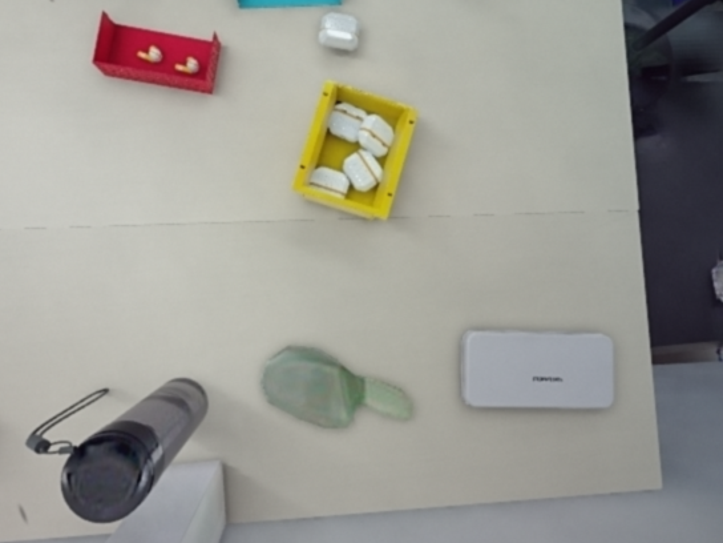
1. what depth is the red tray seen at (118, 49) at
Looks like 49.5 centimetres.
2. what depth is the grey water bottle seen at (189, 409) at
Looks like 43.4 centimetres.
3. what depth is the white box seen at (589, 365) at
Looks like 55.7 centimetres.
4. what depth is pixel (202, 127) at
Looks like 51.1 centimetres.
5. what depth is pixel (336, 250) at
Looks like 53.3 centimetres.
